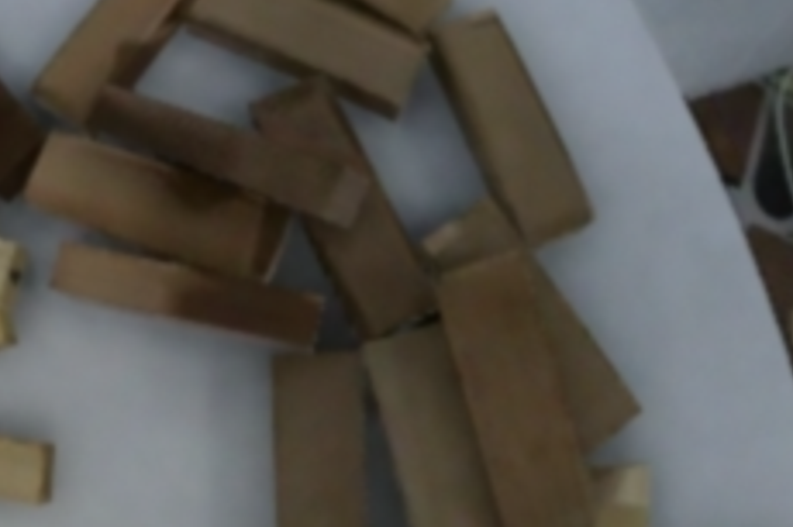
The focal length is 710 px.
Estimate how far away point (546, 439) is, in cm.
15.9
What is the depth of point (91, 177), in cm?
18.1
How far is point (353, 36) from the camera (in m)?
0.190
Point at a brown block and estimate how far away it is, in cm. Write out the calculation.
Location: (301, 459)
Edge pixels: (275, 492), (364, 489)
Apparent size = √((364 - 275)² + (492 - 489)²) = 89 px
Actual size ≈ 2.2 cm
Depth = focal length × actual size / apparent size = 710 × 2.2 / 89 = 17.6 cm
